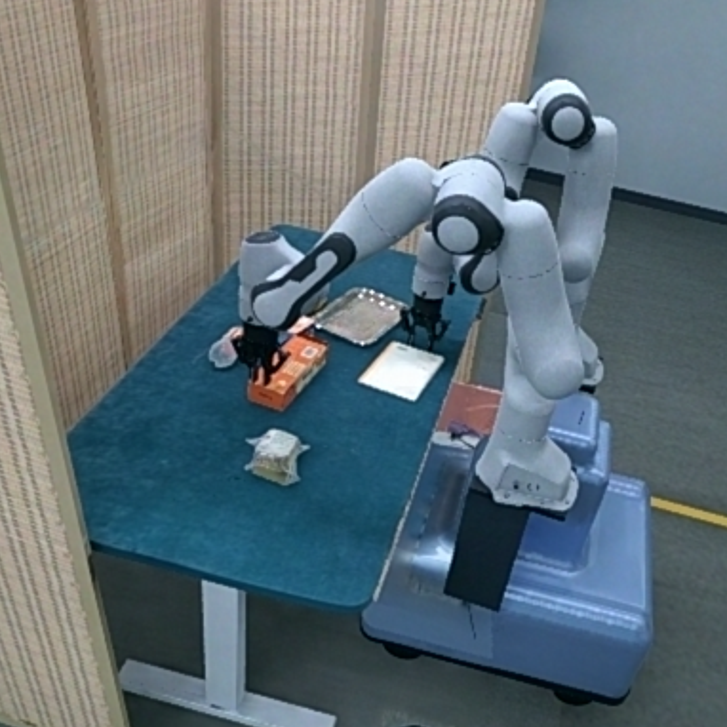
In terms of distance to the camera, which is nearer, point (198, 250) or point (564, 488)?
point (564, 488)

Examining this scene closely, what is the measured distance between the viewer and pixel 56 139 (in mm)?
1991

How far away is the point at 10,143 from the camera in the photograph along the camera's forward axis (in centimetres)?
184.6

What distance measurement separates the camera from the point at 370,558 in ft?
4.825

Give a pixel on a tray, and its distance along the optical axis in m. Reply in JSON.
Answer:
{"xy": [354, 318], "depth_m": 2.170}

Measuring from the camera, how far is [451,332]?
7.117ft

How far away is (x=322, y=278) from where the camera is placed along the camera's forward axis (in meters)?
1.427

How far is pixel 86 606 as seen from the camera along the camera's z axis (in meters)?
1.508

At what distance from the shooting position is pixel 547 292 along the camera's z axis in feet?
4.504

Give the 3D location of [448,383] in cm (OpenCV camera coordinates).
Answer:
(21.3, 5.1, 196.6)

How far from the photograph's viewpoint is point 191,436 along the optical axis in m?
1.710

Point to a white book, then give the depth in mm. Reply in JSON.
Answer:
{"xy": [389, 375], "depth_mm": 1959}

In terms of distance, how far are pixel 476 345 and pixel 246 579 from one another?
1.821 m

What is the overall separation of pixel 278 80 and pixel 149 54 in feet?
1.360

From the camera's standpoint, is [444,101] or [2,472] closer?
[2,472]

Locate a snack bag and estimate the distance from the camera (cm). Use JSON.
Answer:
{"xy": [269, 453], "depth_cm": 160.4}

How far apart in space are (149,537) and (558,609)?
96.8 centimetres

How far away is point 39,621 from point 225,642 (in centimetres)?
40.6

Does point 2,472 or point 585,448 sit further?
point 585,448

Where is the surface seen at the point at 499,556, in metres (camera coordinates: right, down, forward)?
(0.305, 0.432, 1.731)
